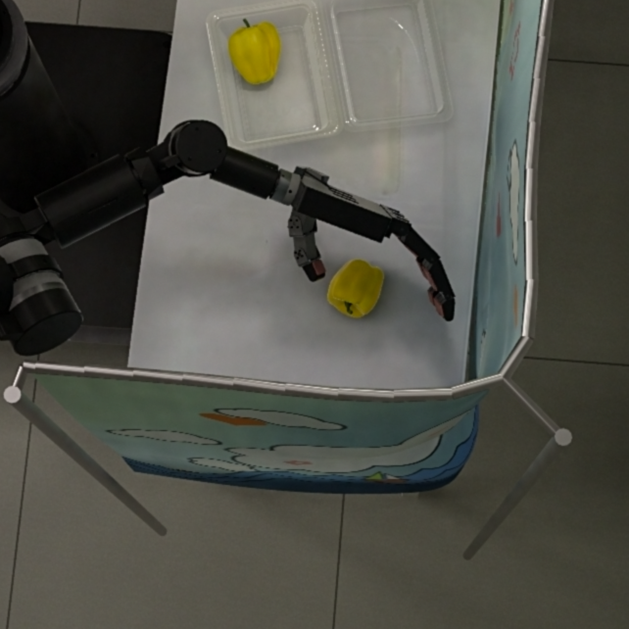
Query: What's the camera's distance to the surface at [400, 309]? In feet, please.
Result: 8.7 feet.
Query: how much behind the surface at [303, 180] is the surface at [125, 274]
In feet, please.
Result: 1.9 feet.
Query: The surface at [425, 362] or the surface at [69, 110]: which one is nearer the camera?
Result: The surface at [425, 362].
